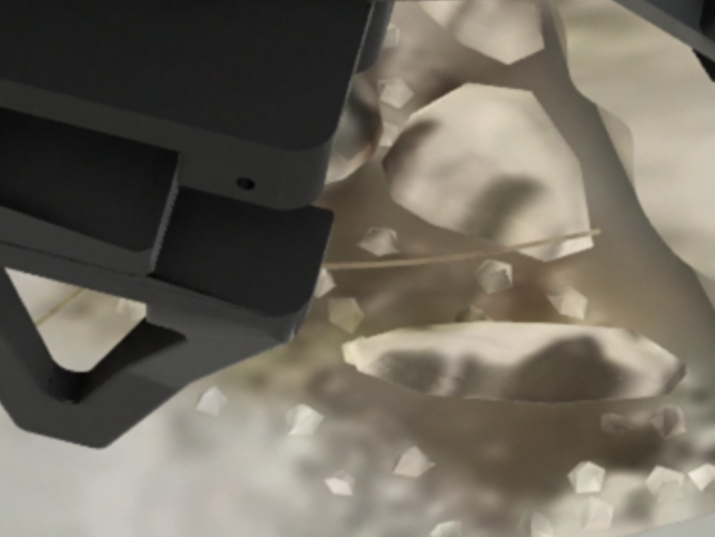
Input: What's the camera depth reading for the spot at pixel (188, 245) in inches? Leave out the unit.
Output: 23.4
Input: please estimate depth for the spot at pixel (74, 173)
In inches, please. Leave out the unit.
Output: 23.2
Input: From this vantage point, how far off is the spot at pixel (196, 40) in inches? Leave out the unit.
Output: 22.7
Input: Now find how far the spot at pixel (65, 186) is from the spot at pixel (188, 245). In inches, please. Leave out the unit.
Output: 0.7
Input: What's the range from the camera to the spot at pixel (152, 403) in inches? Leave out the unit.
Output: 25.2
Input: Under 10 in from the camera, the spot at pixel (65, 186)? Write 1 for yes and 0 for no.
Output: 0
